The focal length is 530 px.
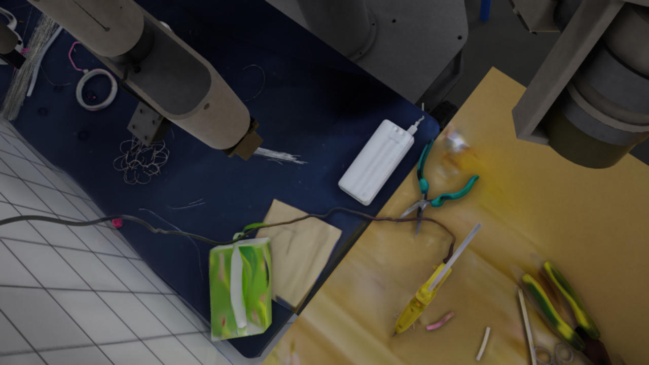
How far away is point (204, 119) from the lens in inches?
14.67

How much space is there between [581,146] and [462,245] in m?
0.435

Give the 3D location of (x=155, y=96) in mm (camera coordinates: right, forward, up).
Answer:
(-116, 368, 59)

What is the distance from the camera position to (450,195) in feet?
3.046

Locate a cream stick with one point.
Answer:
(532, 355)

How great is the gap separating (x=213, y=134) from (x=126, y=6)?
0.106 metres

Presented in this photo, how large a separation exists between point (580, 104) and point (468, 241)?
0.454 metres

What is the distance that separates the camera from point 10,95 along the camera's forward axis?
3.853ft

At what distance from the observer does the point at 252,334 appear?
34.74 inches

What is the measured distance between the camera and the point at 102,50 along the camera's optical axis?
0.347 meters

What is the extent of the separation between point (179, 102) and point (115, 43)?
0.174 ft

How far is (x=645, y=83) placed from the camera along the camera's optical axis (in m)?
0.308

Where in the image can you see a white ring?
[114,85]

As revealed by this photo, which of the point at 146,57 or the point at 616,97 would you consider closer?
the point at 616,97

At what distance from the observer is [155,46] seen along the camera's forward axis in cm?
37.6

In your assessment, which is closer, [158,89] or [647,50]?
[647,50]

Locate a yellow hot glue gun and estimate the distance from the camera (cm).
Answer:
(412,309), 84.4 cm

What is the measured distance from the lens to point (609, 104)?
33.5 centimetres

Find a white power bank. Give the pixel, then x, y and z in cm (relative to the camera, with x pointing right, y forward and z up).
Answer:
[374,172], at (8.9, 95.3, 1.9)

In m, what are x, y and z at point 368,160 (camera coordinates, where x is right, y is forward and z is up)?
(0.079, 0.960, 0.040)

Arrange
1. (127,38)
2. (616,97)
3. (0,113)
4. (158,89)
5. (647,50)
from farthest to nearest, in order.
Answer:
(0,113)
(158,89)
(127,38)
(616,97)
(647,50)
